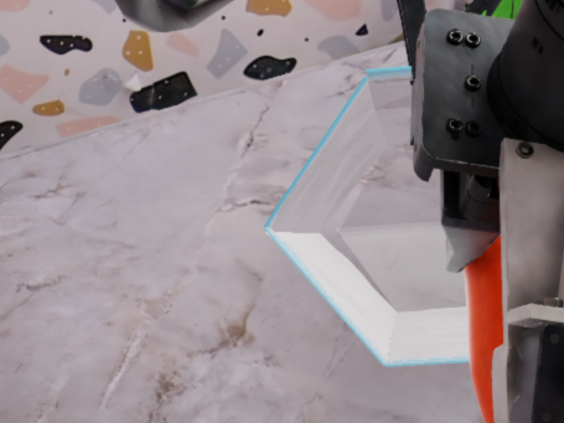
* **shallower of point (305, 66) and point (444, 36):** point (444, 36)
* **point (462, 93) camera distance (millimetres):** 393
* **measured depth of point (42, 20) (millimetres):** 1006
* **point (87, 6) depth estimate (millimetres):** 1013
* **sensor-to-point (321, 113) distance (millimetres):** 986
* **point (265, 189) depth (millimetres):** 916
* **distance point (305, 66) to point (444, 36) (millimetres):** 714
